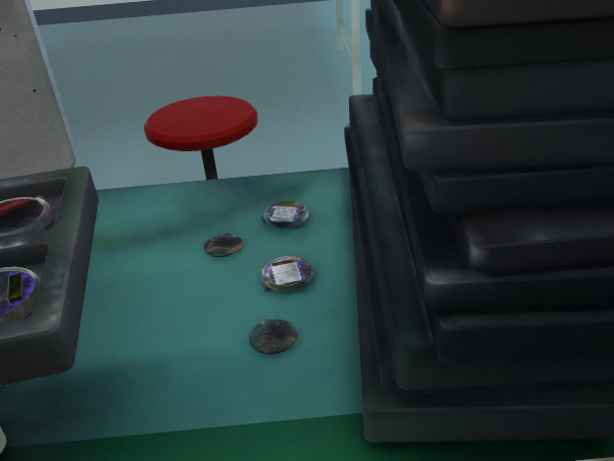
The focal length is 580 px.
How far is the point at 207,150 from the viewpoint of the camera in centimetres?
169.3

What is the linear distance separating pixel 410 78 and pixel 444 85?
0.064 meters

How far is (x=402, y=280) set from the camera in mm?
369

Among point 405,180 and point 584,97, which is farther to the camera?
point 405,180

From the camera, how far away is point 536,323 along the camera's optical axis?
0.959ft

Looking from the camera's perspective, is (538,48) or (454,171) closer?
(538,48)

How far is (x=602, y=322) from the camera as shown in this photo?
0.291 m

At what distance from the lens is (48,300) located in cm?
25.9

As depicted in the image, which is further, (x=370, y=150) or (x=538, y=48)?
(x=370, y=150)

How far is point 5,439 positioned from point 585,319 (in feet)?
1.215

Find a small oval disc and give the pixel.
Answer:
[289, 266]

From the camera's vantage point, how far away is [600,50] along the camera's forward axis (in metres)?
0.276

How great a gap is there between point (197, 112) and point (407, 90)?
4.576 feet

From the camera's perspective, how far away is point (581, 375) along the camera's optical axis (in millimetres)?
335

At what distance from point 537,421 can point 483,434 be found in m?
0.033

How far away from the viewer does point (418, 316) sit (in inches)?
13.41

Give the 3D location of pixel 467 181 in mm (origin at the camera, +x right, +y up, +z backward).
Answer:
(84, 26, -301)

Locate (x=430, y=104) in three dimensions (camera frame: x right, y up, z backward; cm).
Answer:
(6.9, 7.0, -32.1)
